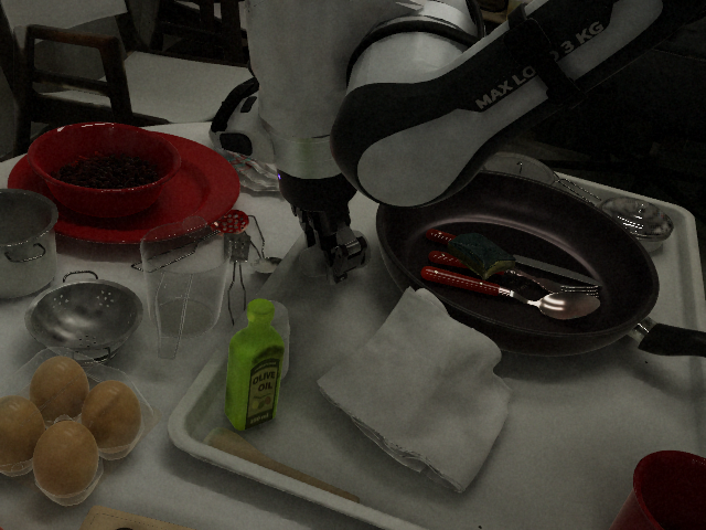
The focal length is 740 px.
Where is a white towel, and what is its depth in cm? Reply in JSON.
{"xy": [416, 399], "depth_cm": 63.8}
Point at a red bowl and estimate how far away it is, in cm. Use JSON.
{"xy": [60, 141], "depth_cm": 85.6}
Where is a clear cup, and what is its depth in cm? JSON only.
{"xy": [183, 309], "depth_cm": 61.3}
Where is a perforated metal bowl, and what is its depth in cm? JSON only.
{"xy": [71, 326], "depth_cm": 67.3}
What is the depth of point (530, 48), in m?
0.410
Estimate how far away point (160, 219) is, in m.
0.843
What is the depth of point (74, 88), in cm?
165.8
